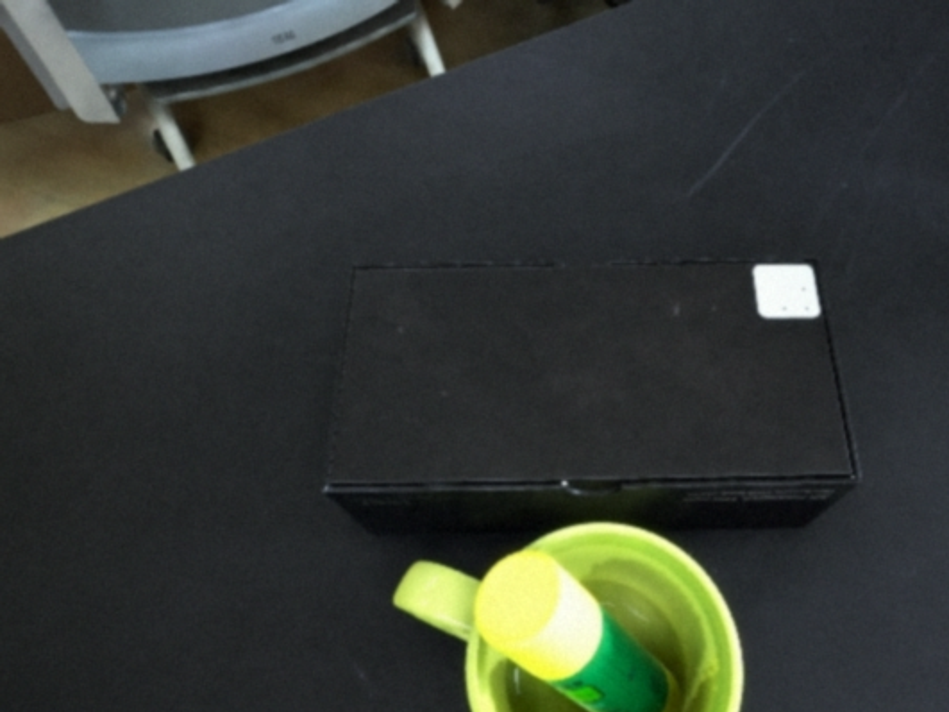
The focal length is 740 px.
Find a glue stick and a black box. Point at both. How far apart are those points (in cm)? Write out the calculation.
Glue stick: at (656, 693), depth ≈ 27.2 cm
Black box: at (597, 351), depth ≈ 29.8 cm
Difference across the image ≈ 12.7 cm
Depth difference = 29.8 − 27.2 = 2.6 cm
Distance = √(difference across the image² + depth difference²) = √(12.7² + 2.6²) = 13.0 cm
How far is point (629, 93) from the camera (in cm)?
46.0
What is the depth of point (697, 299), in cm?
30.9
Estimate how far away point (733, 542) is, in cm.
34.2
